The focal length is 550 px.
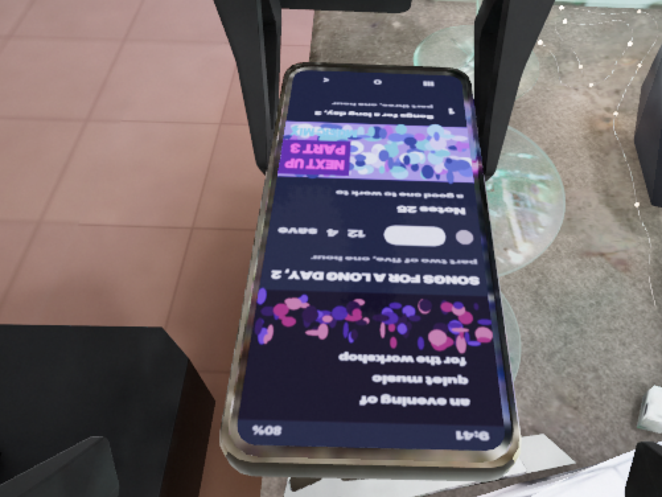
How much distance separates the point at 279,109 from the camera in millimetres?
203

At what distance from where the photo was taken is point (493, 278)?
0.155m

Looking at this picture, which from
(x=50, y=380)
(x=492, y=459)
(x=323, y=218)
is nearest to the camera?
(x=492, y=459)

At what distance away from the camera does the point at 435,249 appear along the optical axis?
0.536 feet

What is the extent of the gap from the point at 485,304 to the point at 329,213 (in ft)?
0.182

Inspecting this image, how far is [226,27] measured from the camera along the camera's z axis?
17.2 cm

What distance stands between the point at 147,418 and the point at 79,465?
35.53 inches

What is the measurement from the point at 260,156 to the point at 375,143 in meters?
0.040

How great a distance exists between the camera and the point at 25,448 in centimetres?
90.7

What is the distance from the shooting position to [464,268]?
0.520 ft

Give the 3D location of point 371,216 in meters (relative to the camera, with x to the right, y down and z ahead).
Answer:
(0.013, -0.010, 0.172)

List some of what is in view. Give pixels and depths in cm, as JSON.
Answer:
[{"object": "small white box", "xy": [658, 418], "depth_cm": 33.0}, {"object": "smartphone", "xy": [367, 194], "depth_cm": 17.8}]

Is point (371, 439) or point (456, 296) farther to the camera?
point (456, 296)

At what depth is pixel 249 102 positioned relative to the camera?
0.178 metres

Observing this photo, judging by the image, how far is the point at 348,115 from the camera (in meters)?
0.202

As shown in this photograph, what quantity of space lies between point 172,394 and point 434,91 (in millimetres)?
855

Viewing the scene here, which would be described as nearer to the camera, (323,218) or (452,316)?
(452,316)

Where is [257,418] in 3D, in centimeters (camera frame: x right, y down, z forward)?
(-1.8, 4.1, 13.3)
